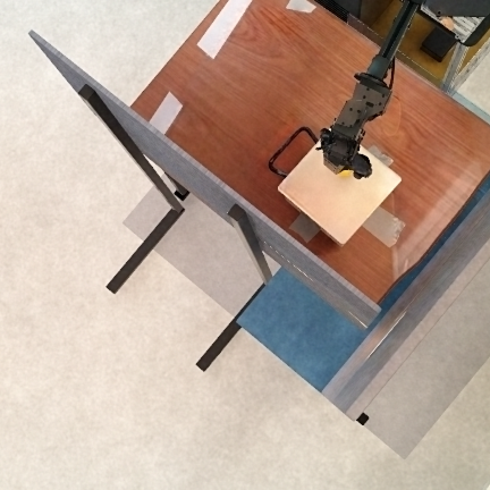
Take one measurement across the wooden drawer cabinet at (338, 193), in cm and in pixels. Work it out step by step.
Real span ≈ 17.5 cm
Opposite edges: (281, 193), (390, 193)
Span in pixels = 390 - 281 = 109 px
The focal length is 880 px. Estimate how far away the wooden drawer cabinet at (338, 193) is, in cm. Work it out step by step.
Depth = focal length · real span / span in pixels = 880 · 17.5 / 109 = 141.3 cm
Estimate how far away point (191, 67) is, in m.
1.62
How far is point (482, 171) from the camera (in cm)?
150.8
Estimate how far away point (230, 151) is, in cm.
158.1
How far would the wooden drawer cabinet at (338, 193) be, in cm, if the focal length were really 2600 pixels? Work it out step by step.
Depth = focal length · real span / span in pixels = 2600 · 17.5 / 109 = 417.4 cm
